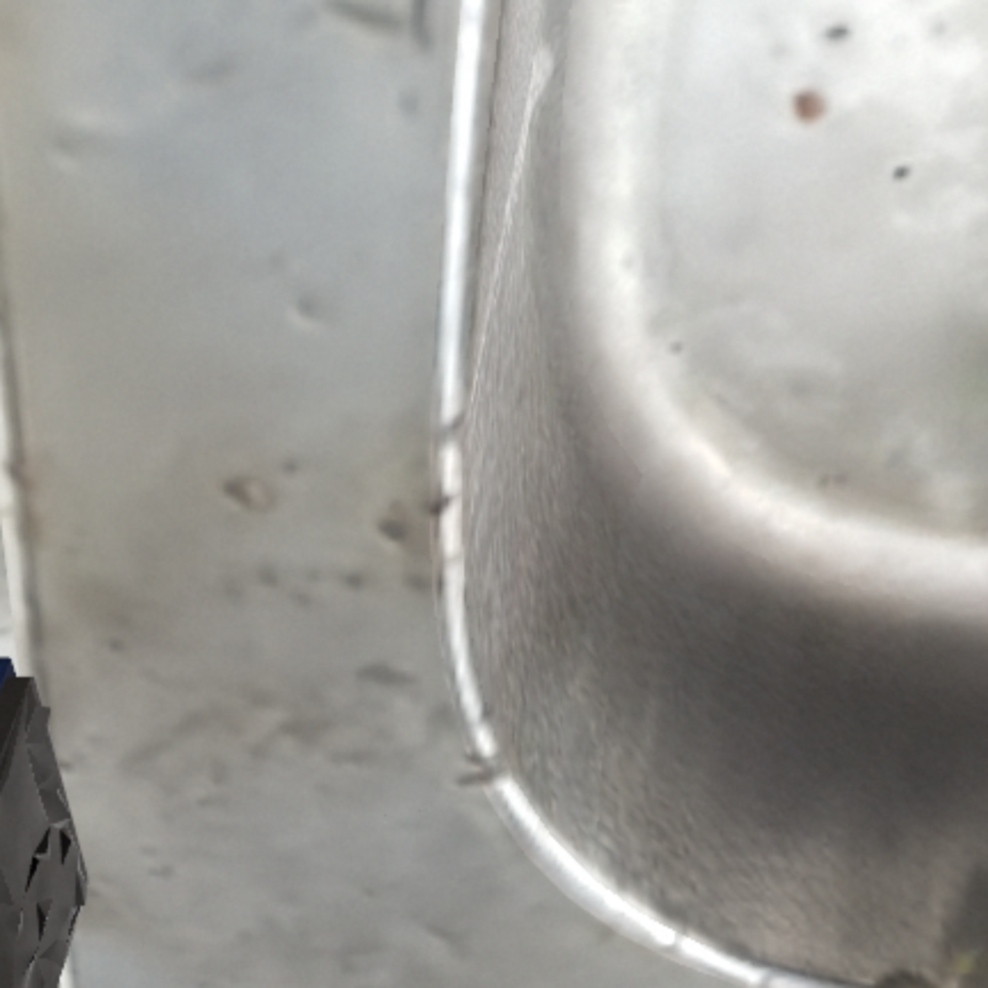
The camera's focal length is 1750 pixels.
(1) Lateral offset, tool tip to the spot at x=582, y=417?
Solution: 0.4 centimeters to the left
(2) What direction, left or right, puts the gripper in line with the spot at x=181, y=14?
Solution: Left
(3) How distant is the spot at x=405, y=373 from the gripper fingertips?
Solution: 8.6 centimeters
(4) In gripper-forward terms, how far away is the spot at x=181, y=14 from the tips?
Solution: 7.8 centimeters
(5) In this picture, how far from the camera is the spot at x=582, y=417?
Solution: 33.8 centimeters
